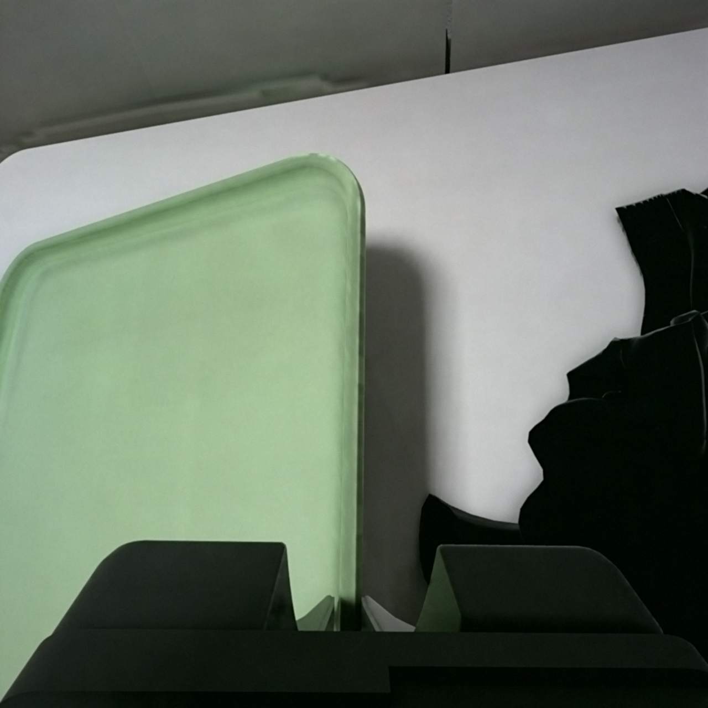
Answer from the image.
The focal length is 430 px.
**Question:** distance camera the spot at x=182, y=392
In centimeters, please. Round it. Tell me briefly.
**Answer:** The spot at x=182, y=392 has a depth from the camera of 21 cm.

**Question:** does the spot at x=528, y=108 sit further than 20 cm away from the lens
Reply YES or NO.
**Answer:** YES

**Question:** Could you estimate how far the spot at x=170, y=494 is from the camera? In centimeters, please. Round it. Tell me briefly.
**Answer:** The estimated depth of the spot at x=170, y=494 from the camera is 20 cm.

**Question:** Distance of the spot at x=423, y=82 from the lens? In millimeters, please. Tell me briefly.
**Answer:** The depth of the spot at x=423, y=82 is 282 mm.

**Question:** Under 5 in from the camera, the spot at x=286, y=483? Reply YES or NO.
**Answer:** NO

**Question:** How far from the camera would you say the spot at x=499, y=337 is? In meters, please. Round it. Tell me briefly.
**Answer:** The depth of the spot at x=499, y=337 is 0.23 m.

